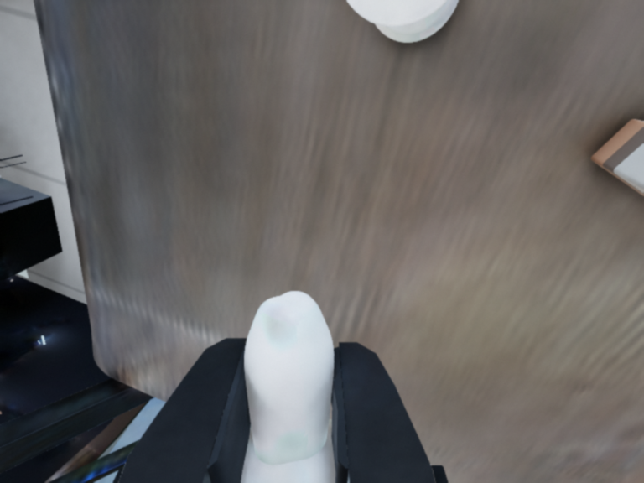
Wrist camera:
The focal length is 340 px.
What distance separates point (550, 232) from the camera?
The depth is 0.131 metres.
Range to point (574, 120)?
I'd say 0.113 metres.
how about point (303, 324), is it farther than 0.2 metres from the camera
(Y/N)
N
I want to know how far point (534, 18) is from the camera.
The camera is 0.105 metres from point (534, 18).
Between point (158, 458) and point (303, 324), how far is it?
About 0.039 metres.
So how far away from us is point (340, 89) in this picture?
Looks like 0.129 metres.
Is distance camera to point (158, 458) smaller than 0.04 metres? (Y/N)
N
